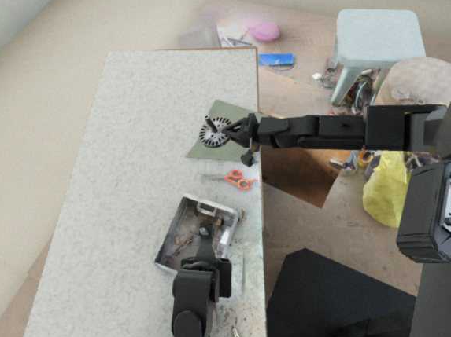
### the pink rounded block at x=262, y=31, width
Round it.
0.2 m

### What is the distance between the camera and the scissors?
(a) 1.1 m
(b) 0.6 m
a

